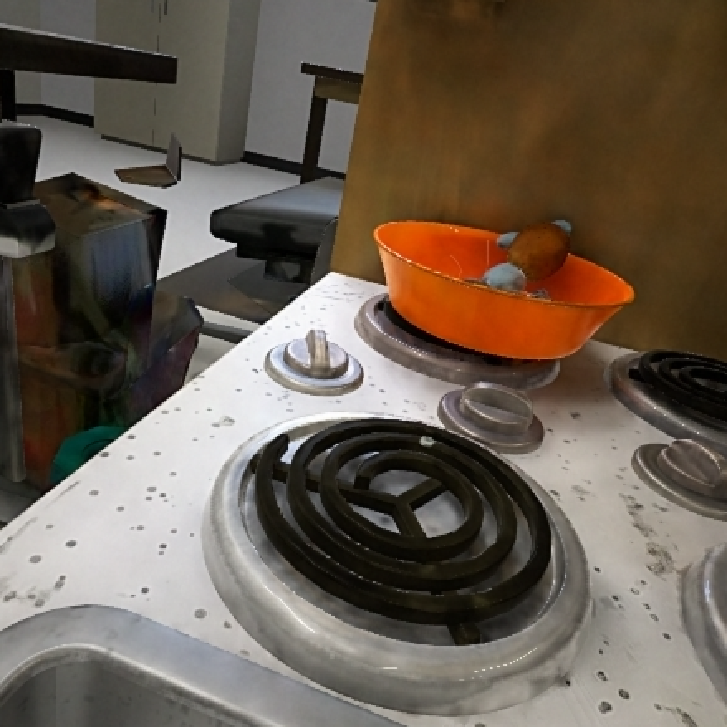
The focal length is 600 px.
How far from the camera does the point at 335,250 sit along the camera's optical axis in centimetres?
48.0

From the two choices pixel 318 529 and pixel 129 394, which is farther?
pixel 129 394

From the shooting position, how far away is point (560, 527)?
22.1 centimetres

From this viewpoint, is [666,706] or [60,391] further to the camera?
[60,391]

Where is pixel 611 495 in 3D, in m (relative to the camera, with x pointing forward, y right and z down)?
(0.268, 0.108, 0.057)

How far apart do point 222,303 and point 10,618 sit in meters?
1.774

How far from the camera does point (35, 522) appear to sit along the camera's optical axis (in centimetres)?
18.9

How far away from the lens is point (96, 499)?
0.203m

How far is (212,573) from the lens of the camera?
0.182 meters

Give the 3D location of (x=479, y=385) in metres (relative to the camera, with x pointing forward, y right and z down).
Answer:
(0.298, 0.057, 0.010)

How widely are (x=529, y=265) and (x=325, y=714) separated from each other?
30.1 centimetres

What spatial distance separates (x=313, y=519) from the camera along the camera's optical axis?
0.618 feet

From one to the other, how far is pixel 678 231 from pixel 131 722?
16.46 inches

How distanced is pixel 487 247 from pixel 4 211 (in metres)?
0.318

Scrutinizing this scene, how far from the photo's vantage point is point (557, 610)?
18.4cm

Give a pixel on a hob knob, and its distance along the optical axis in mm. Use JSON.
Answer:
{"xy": [325, 356], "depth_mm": 301}

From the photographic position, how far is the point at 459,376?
33.9 cm

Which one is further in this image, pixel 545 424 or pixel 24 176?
pixel 545 424
